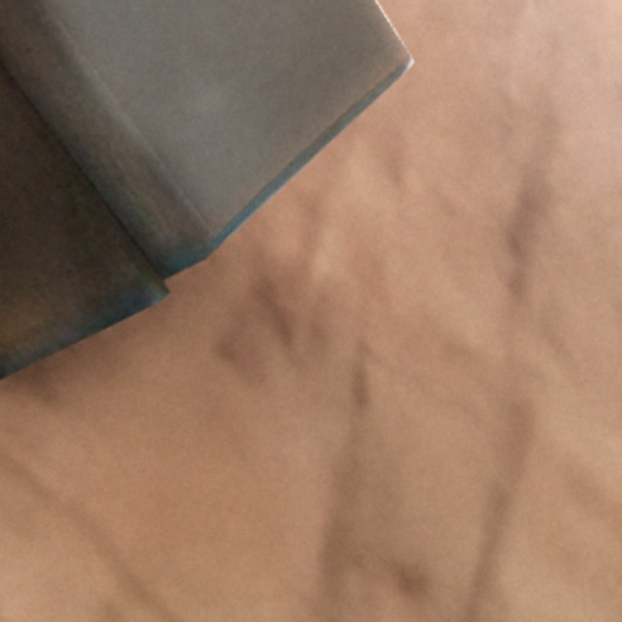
Of the pair the spot at pixel [7, 325] and the spot at pixel [536, 75], the one farther out is the spot at pixel [536, 75].
The spot at pixel [368, 510] sits 0.258 m from the camera.
Measured from the camera, the closer of the spot at pixel [602, 538] and the spot at pixel [334, 498] is the spot at pixel [334, 498].
